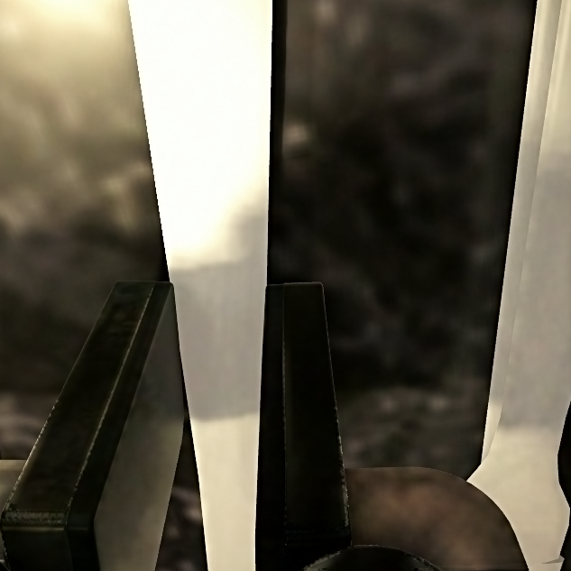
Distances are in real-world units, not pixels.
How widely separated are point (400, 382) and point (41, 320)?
0.048 metres

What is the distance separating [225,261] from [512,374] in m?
0.035

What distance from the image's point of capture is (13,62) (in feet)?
0.213

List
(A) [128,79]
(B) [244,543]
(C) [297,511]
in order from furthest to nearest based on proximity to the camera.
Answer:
(B) [244,543], (A) [128,79], (C) [297,511]

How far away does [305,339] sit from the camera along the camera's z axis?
62 mm

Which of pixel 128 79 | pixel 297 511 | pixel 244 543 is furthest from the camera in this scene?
pixel 244 543

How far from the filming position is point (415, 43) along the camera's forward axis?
64 millimetres

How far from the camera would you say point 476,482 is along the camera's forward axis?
84mm

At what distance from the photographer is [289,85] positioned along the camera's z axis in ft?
0.217

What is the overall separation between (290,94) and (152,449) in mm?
39

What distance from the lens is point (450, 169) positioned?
71mm

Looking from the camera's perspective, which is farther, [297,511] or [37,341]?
[37,341]

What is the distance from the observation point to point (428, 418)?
9.0 centimetres

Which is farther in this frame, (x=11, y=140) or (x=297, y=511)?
(x=11, y=140)

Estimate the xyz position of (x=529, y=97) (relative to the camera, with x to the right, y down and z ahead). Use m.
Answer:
(0.024, -0.019, 0.064)

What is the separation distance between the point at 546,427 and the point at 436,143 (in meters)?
0.036

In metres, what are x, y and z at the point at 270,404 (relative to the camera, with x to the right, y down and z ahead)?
(-0.001, 0.010, 0.054)

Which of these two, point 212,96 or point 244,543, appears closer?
point 212,96

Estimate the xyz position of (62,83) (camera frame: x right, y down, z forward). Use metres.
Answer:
(-0.023, -0.021, 0.066)

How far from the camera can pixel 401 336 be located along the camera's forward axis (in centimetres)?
8.3

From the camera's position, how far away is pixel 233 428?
83mm

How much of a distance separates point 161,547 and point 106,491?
6.6 centimetres

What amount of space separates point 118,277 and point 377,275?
3.2 centimetres
